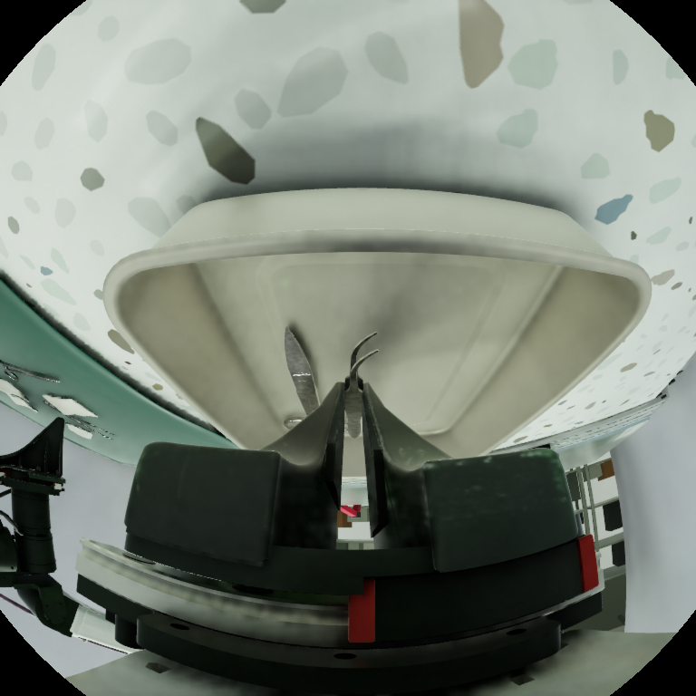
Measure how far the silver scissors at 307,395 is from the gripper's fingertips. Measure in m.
0.047 meters

